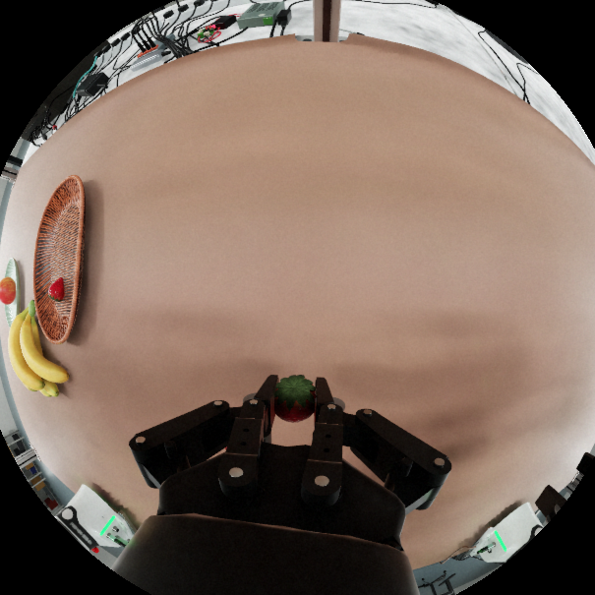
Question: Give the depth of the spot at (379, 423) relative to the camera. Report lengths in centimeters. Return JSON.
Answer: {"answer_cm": 9.3}

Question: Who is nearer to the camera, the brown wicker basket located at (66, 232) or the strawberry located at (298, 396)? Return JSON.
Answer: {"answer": "strawberry"}

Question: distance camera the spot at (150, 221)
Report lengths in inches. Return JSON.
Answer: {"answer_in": 9.0}

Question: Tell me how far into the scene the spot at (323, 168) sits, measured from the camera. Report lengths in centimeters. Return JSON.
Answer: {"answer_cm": 21.3}

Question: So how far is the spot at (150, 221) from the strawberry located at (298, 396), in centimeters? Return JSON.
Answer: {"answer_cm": 25.7}

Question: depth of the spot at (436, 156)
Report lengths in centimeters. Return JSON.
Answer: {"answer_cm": 20.2}

